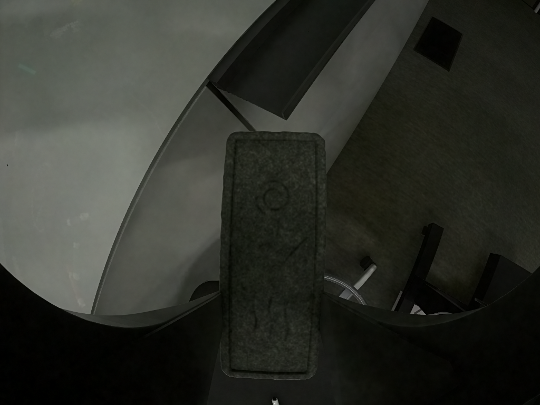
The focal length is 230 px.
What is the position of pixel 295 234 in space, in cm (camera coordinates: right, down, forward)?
(1.1, 1.4, 10.4)

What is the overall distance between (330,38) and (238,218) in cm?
18.4

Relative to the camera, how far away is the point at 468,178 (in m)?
0.844

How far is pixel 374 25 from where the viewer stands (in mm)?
425

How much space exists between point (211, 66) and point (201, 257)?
0.321 m

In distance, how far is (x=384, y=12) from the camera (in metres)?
0.422

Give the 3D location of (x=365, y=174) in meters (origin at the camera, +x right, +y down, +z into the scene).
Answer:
(0.432, -0.126, 0.994)

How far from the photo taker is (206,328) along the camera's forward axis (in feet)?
0.246

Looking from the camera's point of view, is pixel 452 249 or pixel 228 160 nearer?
pixel 228 160

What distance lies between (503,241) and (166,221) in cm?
141.7

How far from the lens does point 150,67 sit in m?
0.129

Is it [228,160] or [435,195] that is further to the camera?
[435,195]

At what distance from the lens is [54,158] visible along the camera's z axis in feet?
0.335

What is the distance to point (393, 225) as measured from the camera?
0.937 metres

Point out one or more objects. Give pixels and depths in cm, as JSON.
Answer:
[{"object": "black whiteboard eraser", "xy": [281, 207], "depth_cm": 10.6}, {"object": "marker tray", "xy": [285, 67], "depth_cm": 17.9}]

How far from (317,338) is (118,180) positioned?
18.2 centimetres

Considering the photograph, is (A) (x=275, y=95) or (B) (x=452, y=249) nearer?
(A) (x=275, y=95)

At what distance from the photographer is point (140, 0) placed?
87 millimetres
